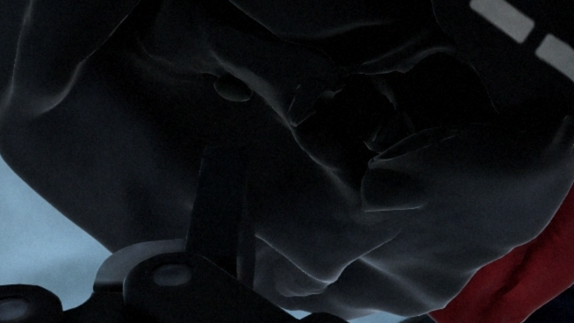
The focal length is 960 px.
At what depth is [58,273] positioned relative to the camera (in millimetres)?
386

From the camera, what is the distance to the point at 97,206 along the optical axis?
0.258 metres

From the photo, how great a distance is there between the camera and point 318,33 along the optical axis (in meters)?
0.196

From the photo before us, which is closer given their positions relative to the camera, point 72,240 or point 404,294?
point 404,294

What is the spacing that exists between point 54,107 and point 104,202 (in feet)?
0.093

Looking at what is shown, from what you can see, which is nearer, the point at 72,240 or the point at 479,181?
the point at 479,181

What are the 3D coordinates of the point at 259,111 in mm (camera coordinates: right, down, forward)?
(-7, -12, 235)

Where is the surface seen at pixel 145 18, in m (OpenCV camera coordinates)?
(-0.034, -0.034, 0.232)

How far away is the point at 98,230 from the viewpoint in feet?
0.862

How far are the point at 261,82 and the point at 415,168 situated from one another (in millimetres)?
39

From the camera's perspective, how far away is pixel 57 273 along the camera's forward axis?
0.386 meters

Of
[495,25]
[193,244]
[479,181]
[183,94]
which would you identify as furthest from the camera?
[183,94]

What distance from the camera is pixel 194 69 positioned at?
231 millimetres

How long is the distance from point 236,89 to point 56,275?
18.8 cm

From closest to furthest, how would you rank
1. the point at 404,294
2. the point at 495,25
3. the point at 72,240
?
the point at 495,25 → the point at 404,294 → the point at 72,240

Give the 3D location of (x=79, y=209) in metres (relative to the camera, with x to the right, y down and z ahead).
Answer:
(-0.056, 0.013, 0.259)

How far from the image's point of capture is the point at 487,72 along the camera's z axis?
0.185 metres

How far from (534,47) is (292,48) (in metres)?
0.049

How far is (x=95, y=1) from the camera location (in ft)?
0.730

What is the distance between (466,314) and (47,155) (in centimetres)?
13.1

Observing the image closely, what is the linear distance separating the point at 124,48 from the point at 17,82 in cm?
2.8

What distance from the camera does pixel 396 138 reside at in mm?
197

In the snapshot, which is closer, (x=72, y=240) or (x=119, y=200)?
(x=119, y=200)
